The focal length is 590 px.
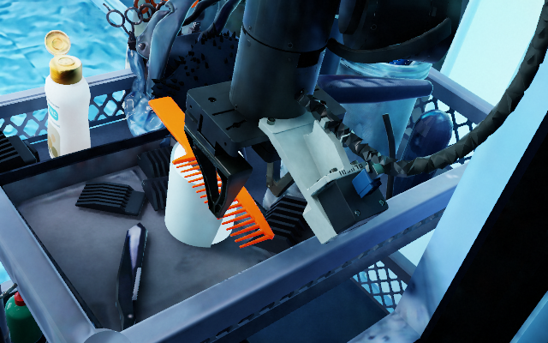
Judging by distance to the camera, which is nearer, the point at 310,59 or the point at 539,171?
the point at 539,171

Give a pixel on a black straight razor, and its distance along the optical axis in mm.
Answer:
[128,269], 513 mm

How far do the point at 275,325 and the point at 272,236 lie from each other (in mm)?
423

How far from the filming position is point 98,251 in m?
0.536

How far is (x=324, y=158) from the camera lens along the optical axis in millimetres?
380

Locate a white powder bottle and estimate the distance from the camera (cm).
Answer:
[68, 94], 56.2 cm

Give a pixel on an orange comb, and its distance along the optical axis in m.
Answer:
(164, 104), 0.573 m

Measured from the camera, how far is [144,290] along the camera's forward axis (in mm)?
511

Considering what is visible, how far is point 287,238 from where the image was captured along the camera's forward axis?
0.498m

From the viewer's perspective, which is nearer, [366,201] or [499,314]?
[366,201]

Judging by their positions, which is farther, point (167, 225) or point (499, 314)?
point (167, 225)

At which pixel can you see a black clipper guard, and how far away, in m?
[104,193], 0.581 m

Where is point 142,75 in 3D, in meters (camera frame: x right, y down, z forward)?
(-0.153, -0.111, 0.684)

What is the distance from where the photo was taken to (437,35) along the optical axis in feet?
1.150

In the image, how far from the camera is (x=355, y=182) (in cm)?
35.9

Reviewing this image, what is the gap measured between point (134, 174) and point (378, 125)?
276mm

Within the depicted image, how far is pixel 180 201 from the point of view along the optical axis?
532mm

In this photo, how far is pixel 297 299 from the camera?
539 millimetres

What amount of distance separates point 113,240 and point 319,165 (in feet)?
0.833

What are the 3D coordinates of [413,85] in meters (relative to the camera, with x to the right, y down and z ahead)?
(0.131, -0.081, 0.549)

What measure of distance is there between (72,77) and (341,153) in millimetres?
315
